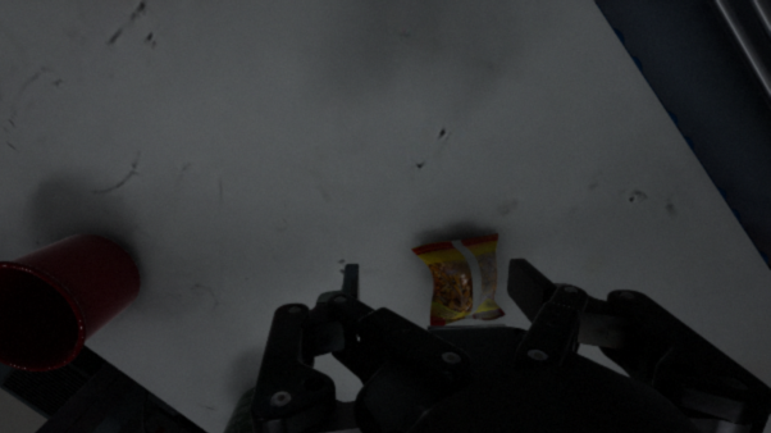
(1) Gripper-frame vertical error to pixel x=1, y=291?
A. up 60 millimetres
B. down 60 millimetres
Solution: B.
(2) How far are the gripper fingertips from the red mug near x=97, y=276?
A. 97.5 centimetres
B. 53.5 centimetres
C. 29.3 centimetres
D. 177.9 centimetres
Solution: C.
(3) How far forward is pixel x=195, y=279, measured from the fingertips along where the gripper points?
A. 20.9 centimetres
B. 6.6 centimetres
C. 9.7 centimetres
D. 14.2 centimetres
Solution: D.
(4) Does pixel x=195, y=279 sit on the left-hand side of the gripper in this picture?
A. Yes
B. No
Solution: A.
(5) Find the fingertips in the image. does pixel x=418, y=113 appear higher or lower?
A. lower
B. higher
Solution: B.
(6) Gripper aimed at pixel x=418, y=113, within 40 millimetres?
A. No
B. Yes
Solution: A.
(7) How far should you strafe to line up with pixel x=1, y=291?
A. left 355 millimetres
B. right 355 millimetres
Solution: A.
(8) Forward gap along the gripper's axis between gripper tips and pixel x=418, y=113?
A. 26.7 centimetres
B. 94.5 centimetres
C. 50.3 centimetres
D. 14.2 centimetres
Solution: D.
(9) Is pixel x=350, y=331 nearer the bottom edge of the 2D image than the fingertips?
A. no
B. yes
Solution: B.
